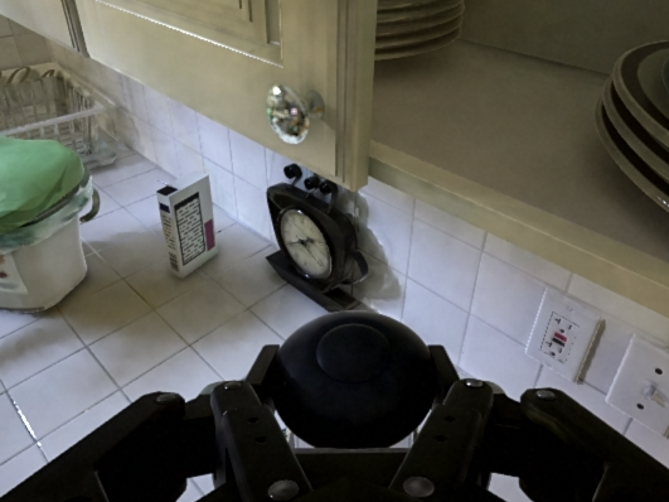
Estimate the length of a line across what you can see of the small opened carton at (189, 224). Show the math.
Real size: about 9.6 cm
Edge pixels: (162, 229), (213, 220)
Size in pixels = sqrt((213 - 162)^2 + (229 - 220)^2) = 52 px
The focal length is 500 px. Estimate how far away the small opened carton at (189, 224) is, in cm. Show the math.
Distance = focal length * real size / size in pixels = 500 * 9.6 / 52 = 92.3 cm
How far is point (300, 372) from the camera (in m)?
0.17
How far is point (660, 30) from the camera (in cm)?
42.7
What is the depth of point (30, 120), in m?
1.45
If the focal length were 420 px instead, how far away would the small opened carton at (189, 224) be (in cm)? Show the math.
Distance = focal length * real size / size in pixels = 420 * 9.6 / 52 = 77.5 cm
